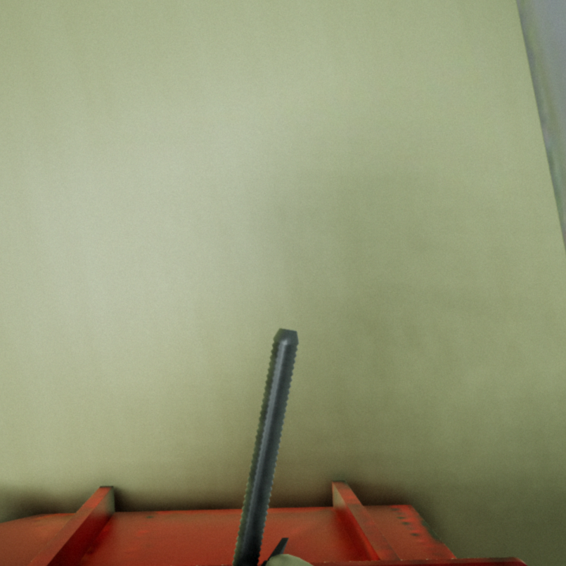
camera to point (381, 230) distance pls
204 millimetres

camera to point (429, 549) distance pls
162 millimetres

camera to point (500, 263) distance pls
207 millimetres

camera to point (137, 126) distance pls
199 millimetres

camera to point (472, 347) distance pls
206 millimetres

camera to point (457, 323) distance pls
206 millimetres

